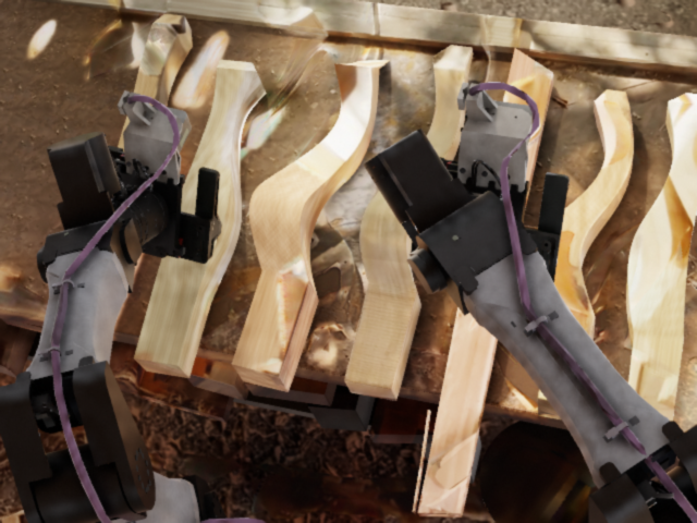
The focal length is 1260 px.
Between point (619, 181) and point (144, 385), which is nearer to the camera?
point (619, 181)

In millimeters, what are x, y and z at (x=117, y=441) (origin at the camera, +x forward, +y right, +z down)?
(964, -177, 138)

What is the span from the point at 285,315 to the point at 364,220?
138mm

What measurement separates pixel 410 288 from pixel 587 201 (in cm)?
22.2

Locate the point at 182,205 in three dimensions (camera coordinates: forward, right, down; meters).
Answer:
(1.466, -0.193, -0.065)

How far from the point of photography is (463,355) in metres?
1.383

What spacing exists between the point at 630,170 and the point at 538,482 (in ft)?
1.502

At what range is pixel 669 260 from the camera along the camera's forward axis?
1.335 m

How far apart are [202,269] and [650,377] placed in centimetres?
51.1

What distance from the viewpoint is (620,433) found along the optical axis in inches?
33.94

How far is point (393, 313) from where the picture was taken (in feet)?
4.560

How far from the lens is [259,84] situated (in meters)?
1.563

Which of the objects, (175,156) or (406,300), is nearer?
(175,156)

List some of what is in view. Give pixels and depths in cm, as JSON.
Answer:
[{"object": "light wood curved leg", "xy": [381, 236], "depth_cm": 140.9}, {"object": "large leg blank", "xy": [291, 189], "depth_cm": 144.2}, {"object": "reddish wooden plank", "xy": [471, 362], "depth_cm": 137.9}]

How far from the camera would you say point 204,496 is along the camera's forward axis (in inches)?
48.89

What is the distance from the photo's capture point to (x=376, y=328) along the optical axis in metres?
1.386

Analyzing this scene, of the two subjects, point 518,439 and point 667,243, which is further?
point 518,439

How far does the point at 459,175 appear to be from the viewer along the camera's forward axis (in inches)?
43.89
